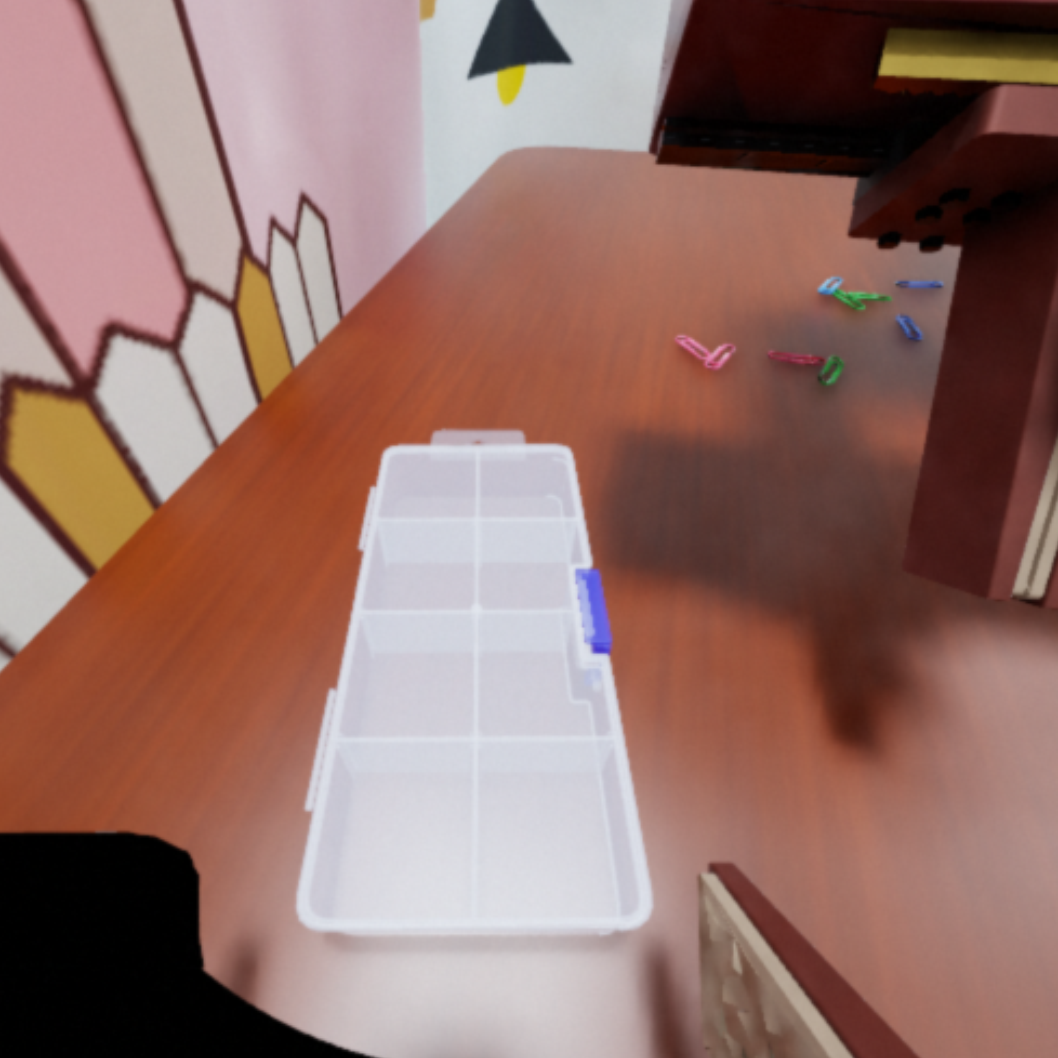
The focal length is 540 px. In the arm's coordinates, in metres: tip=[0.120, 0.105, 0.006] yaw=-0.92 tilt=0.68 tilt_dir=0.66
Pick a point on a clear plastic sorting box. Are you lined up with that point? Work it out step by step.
Clear plastic sorting box: at (464, 818)
Where the gripper would land, going straight down: (444, 979)
Gap right in the picture ≈ 0.004 m
Gap up in the picture ≈ 0.022 m
Picture right, in the arm's axes = (cos(yaw), sin(yaw)) = (cos(-0.92), sin(-0.92)) = (0.606, -0.796)
Picture up, in the arm's axes = (-sin(yaw), cos(yaw)) = (0.796, 0.606)
Move = gap right × picture right + gap up × picture up = 0.004 × (0.606, -0.796) + 0.022 × (0.796, 0.606) = (0.020, 0.010) m
Target = tip + move = (0.120, 0.105) + (0.020, 0.010) = (0.140, 0.115) m
Distance to move = √(0.020² + 0.010²) = 0.022 m
Lined up (within 0.02 m)? 0.022 ≥ 0.02, so no
